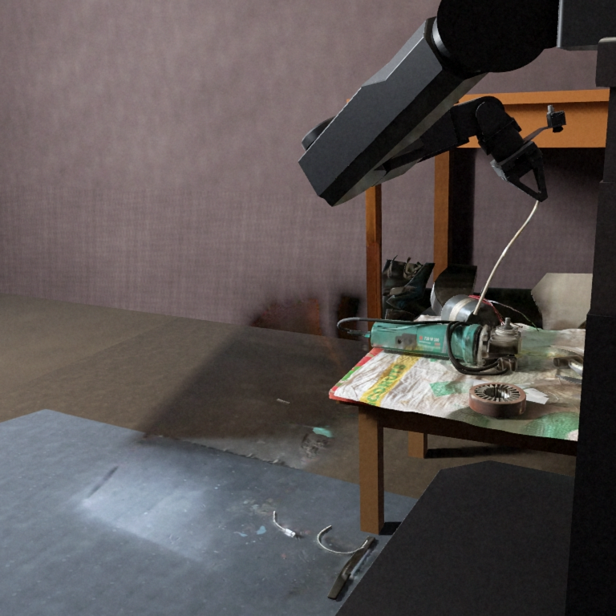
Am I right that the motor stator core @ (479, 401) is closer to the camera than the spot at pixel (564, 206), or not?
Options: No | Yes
Yes
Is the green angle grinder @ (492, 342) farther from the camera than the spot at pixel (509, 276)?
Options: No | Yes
No
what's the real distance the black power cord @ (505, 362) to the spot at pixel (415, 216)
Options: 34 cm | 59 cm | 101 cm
101 cm
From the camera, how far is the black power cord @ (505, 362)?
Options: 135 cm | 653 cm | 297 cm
135 cm
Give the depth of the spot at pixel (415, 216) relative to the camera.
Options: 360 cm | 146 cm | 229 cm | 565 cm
229 cm
